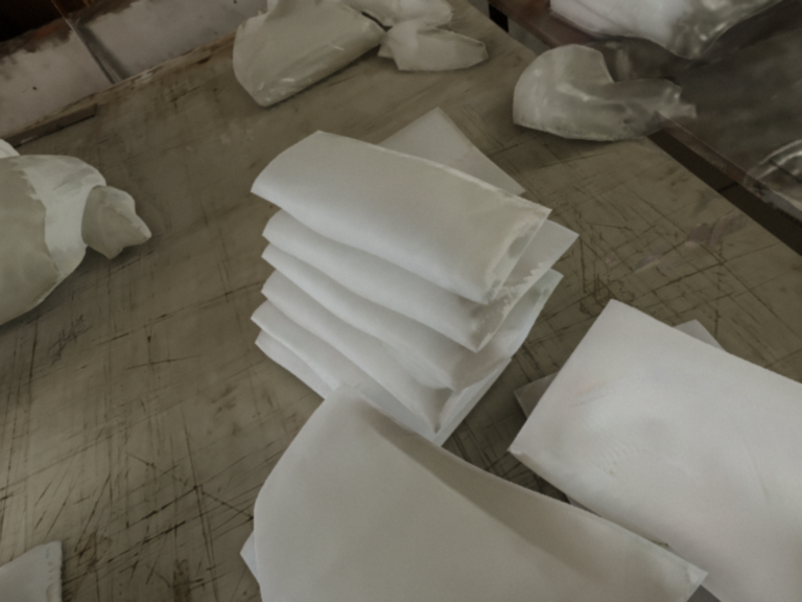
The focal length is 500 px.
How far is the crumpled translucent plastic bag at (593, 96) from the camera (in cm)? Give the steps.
Physical size: about 24.6 cm
Edge pixels: (520, 76), (655, 114)
Size in the image = sqrt((655 - 520)^2 + (114 - 76)^2) = 140 px
Distance = focal length * physical size / size in the image = 500 * 24.6 / 140 = 87.9 cm
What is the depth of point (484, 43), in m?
1.12
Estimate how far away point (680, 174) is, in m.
0.77
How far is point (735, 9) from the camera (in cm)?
80.8
